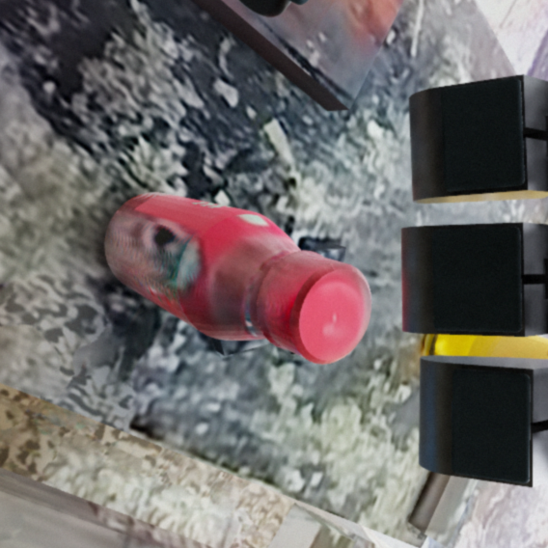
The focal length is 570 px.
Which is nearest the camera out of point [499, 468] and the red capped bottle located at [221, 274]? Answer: point [499, 468]
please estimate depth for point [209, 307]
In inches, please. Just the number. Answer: 8.8
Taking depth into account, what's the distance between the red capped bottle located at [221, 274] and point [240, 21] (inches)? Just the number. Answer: 6.7
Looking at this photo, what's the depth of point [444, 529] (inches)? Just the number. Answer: 20.7
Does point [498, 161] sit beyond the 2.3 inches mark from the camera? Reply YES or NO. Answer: YES
